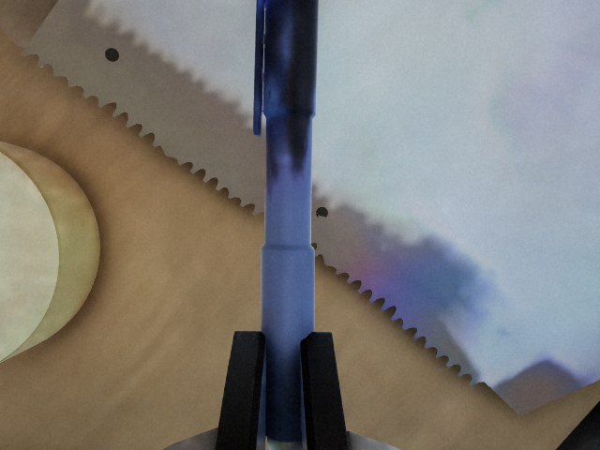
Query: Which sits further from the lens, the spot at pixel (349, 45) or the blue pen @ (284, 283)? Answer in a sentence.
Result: In terms of distance to the camera, between the blue pen @ (284, 283) and the spot at pixel (349, 45) the larger belongs to the spot at pixel (349, 45).
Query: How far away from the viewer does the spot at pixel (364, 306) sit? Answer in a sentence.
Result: The picture puts the spot at pixel (364, 306) at a depth of 242 millimetres.
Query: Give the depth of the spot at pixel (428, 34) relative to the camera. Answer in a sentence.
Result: The picture puts the spot at pixel (428, 34) at a depth of 227 millimetres.
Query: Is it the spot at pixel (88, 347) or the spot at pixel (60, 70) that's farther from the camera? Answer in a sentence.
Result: Looking at the spot at pixel (88, 347) and the spot at pixel (60, 70), the one further back is the spot at pixel (88, 347).
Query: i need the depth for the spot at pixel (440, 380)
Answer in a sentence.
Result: Seen from the camera, the spot at pixel (440, 380) lies at a depth of 244 millimetres.
